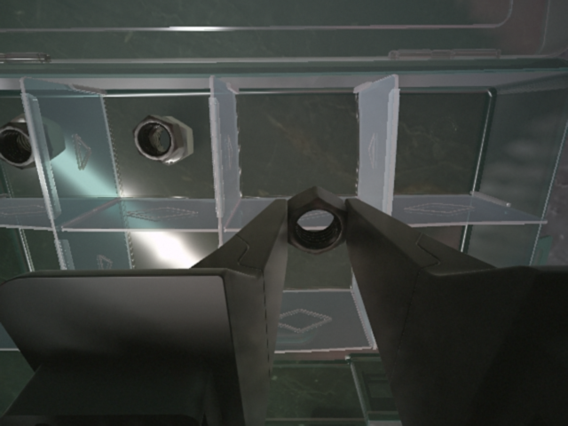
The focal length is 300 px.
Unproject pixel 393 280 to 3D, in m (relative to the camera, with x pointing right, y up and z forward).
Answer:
(0.025, -0.016, 0.069)

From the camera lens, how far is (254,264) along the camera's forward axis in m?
0.060

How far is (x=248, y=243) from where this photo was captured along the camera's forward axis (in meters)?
0.070

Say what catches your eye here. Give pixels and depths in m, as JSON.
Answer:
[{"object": "black nut", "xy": [319, 242], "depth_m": 0.109}]

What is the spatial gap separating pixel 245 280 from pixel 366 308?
0.181 ft

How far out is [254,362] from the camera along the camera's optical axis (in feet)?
0.179

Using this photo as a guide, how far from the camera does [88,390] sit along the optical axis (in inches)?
1.49

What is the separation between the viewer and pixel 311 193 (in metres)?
0.103

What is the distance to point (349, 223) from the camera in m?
0.099

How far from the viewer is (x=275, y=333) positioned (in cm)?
8.1

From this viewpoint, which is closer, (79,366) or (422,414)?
(79,366)

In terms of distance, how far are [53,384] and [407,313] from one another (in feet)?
0.201

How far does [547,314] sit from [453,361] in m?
0.018

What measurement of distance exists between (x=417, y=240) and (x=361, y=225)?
0.72 inches

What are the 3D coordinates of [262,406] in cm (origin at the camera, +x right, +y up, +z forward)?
(-0.5, -4.3, 6.6)

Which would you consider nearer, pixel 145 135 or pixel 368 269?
pixel 368 269

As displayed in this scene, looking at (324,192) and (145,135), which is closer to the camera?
(324,192)

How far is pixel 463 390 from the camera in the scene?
48 millimetres
